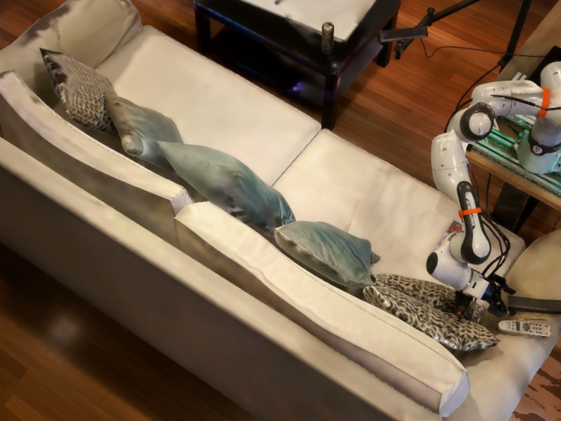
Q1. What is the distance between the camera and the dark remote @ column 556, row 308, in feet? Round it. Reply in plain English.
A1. Along the camera's viewing axis, the dark remote @ column 556, row 308 is 9 ft out.

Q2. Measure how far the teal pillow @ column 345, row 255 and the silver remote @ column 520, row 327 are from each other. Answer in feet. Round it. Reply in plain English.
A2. Between the teal pillow @ column 345, row 255 and the silver remote @ column 520, row 327, the distance is 2 ft.

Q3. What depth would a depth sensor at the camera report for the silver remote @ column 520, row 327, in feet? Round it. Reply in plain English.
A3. The depth of the silver remote @ column 520, row 327 is 9 ft.

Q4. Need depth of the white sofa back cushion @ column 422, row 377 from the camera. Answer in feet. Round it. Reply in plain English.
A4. The white sofa back cushion @ column 422, row 377 appears at a camera distance of 8 ft.

